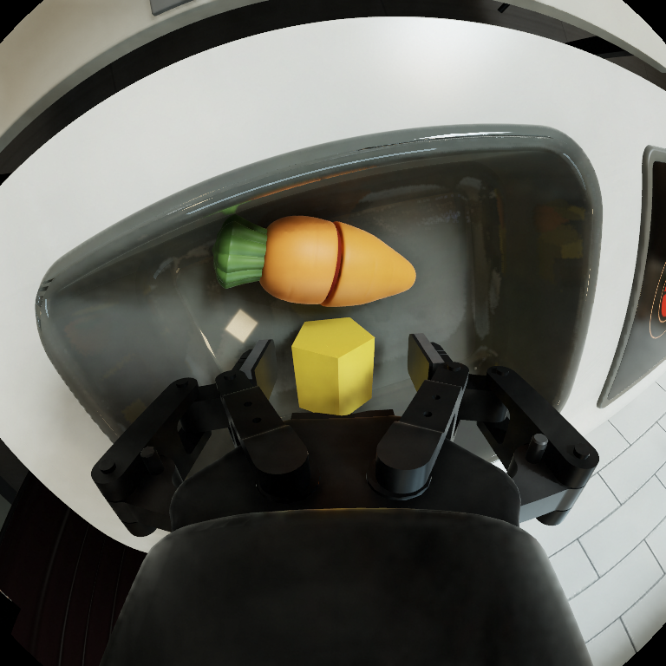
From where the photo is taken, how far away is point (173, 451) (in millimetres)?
85

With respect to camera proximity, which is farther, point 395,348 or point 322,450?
point 395,348

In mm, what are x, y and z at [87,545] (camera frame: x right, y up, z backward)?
(-959, -827, -697)

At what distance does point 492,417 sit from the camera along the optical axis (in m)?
0.10

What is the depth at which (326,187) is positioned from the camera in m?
0.12

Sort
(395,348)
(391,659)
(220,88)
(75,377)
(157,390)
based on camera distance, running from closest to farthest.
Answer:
1. (391,659)
2. (220,88)
3. (75,377)
4. (157,390)
5. (395,348)

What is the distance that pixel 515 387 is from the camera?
0.297 ft

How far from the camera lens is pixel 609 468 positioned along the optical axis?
15.7 cm

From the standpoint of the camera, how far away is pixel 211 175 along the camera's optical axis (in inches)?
2.85

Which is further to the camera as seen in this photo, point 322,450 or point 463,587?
point 322,450

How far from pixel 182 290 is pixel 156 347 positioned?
0.105 feet

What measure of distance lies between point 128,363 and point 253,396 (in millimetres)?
75

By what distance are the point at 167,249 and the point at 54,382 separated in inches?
3.28

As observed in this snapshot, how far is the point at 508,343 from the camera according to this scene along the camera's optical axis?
17.5 cm

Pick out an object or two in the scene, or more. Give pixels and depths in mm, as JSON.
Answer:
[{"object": "yellow block", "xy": [344, 372], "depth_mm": 138}, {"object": "orange toy carrot", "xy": [366, 271], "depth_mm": 118}]

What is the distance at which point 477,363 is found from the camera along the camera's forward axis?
195 millimetres

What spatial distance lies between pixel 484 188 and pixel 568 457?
5.33 inches

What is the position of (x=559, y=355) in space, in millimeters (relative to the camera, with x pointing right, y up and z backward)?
(126, -13, -136)
